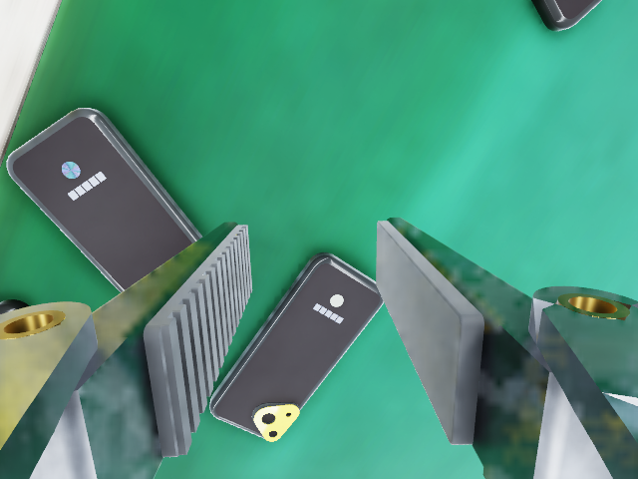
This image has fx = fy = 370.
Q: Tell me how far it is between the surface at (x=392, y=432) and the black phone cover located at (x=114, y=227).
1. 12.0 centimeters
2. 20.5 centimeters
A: 2.
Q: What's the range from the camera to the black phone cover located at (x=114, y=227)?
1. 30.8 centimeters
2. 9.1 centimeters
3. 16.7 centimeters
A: 3.
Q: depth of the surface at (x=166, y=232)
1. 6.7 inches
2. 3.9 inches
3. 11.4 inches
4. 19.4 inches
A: 1.
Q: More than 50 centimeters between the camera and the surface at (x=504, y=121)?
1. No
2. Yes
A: 1.
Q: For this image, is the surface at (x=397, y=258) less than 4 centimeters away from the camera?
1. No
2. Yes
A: 1.
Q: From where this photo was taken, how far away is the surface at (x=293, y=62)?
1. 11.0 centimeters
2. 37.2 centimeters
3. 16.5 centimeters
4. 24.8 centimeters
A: 3.
